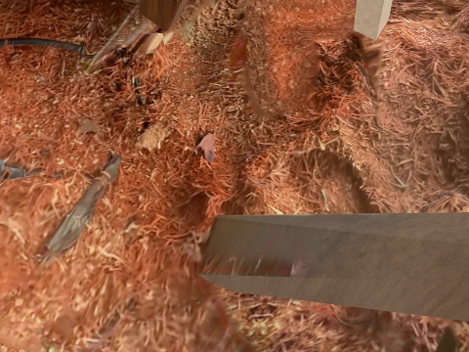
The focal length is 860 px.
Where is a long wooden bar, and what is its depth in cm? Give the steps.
Position in the image: (376, 251)
Edges: (332, 214), (332, 304)
Span in the image = 304 - 214 = 90 px
Physical span: about 12.5 cm
Depth = focal length * physical span / span in the image = 860 * 12.5 / 90 = 119.4 cm
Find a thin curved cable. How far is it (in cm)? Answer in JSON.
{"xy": [68, 47], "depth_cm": 161.1}
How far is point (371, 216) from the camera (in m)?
1.163
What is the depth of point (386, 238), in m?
1.087
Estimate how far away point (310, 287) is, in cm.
120.3
